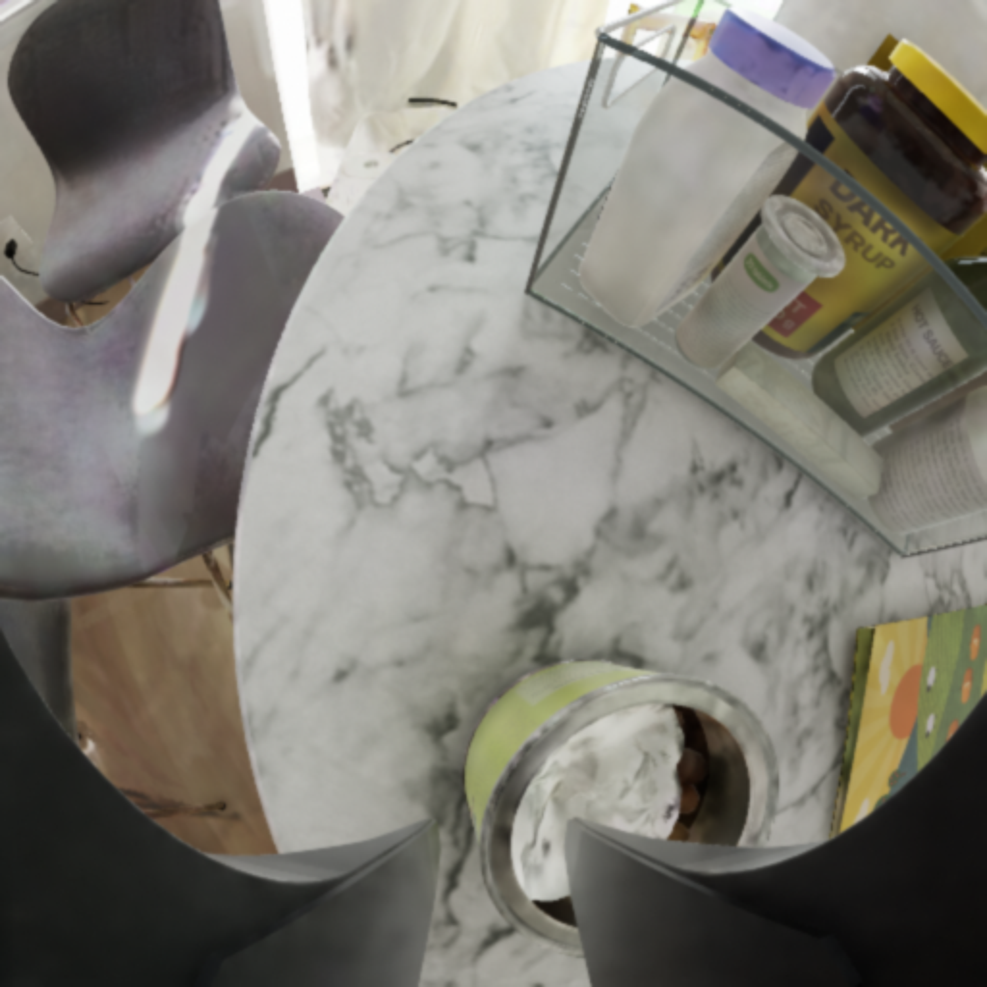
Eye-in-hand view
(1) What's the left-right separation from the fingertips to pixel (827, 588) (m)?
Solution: 0.155 metres to the right.
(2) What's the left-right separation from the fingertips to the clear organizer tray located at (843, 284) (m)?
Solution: 0.104 metres to the right.
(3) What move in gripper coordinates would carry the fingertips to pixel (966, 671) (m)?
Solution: 0.279 metres to the right / 0.044 metres down / 0.078 metres forward.
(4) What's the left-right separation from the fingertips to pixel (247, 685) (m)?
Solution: 0.090 metres to the left.
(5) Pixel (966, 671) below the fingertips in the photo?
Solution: No.
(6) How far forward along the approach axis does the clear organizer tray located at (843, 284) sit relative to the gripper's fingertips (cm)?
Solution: 4.5 centimetres.
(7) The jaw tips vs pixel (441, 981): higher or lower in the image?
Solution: Higher.
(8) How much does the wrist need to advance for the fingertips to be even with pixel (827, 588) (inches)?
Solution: 4.0 inches.
